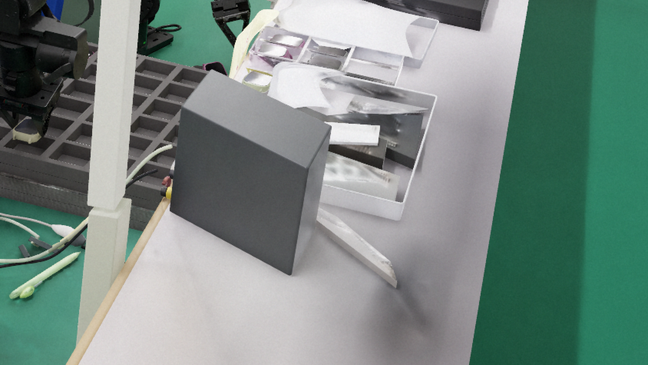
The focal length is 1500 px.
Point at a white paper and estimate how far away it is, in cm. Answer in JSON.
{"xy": [345, 31], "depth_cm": 237.2}
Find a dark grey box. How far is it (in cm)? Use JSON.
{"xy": [224, 145], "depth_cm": 177.8}
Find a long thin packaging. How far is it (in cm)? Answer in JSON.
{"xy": [325, 220], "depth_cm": 188.9}
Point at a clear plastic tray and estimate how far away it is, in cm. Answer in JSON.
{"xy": [397, 95], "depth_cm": 223.3}
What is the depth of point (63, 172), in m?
2.268
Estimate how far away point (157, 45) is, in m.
2.837
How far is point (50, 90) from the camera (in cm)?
222.2
